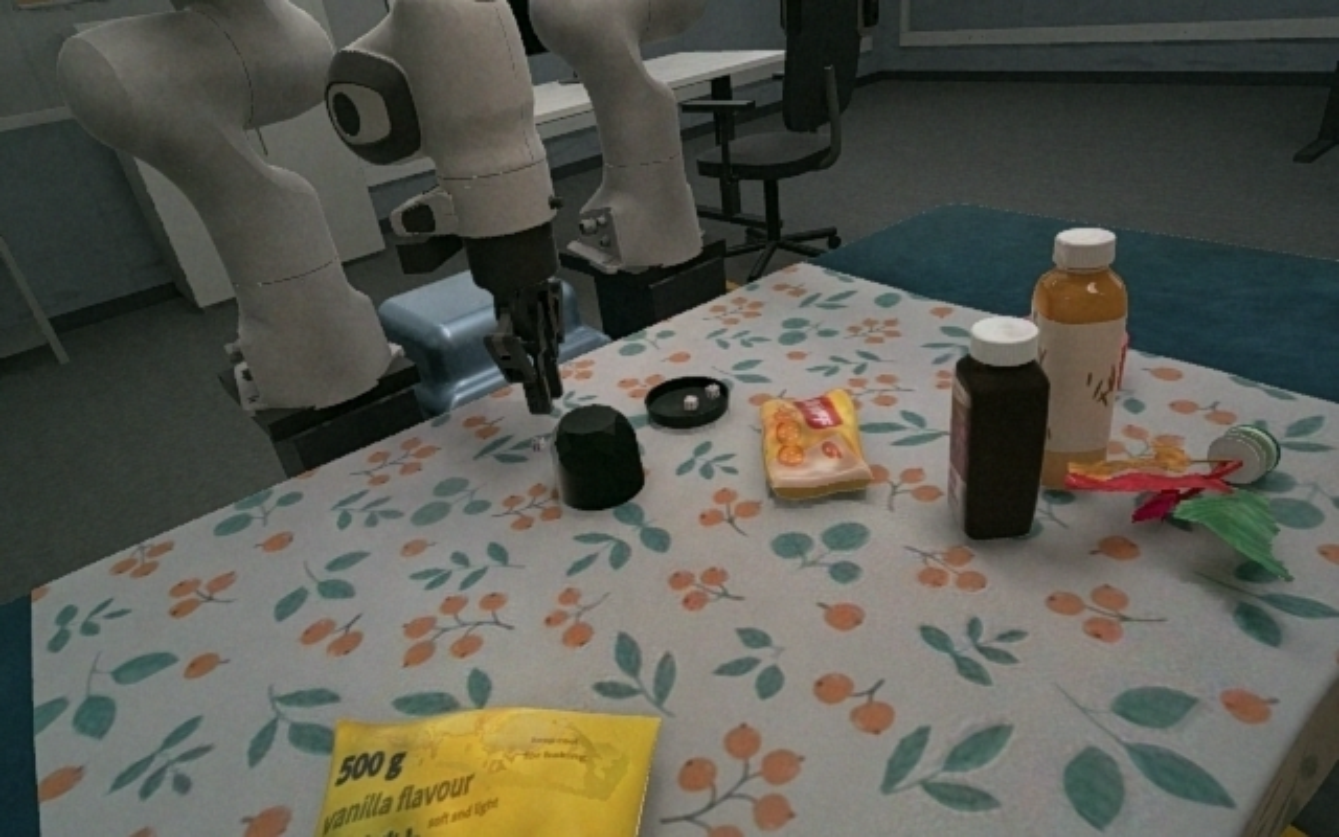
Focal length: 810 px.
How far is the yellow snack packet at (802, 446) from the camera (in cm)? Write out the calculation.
True size ≈ 8.1 cm
Edge pixels: (763, 454), (859, 436)
Apparent size = sqrt((859 - 763)^2 + (454 - 436)^2) = 98 px
Depth = focal length * true size / apparent size = 810 * 8.1 / 98 = 66.9 cm
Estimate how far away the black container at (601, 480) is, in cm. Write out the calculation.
True size ≈ 9.0 cm
Edge pixels: (585, 405), (606, 510)
Apparent size = sqrt((606 - 585)^2 + (510 - 405)^2) = 107 px
Depth = focal length * true size / apparent size = 810 * 9.0 / 107 = 68.1 cm
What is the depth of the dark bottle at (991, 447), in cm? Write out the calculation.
True size ≈ 6.1 cm
Edge pixels: (950, 445), (1043, 450)
Apparent size = sqrt((1043 - 950)^2 + (450 - 445)^2) = 93 px
Depth = focal length * true size / apparent size = 810 * 6.1 / 93 = 53.1 cm
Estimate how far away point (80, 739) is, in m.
0.53
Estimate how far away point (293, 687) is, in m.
0.54
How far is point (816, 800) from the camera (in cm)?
42.1
